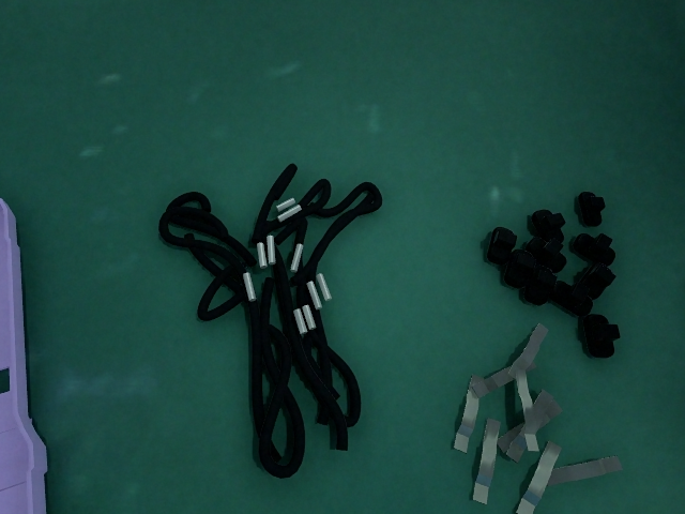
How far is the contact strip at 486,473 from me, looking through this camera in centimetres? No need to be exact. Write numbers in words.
eleven centimetres

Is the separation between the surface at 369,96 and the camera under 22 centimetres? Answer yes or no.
yes

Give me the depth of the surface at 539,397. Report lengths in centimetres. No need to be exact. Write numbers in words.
twelve centimetres

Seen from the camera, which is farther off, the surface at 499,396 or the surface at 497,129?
the surface at 497,129

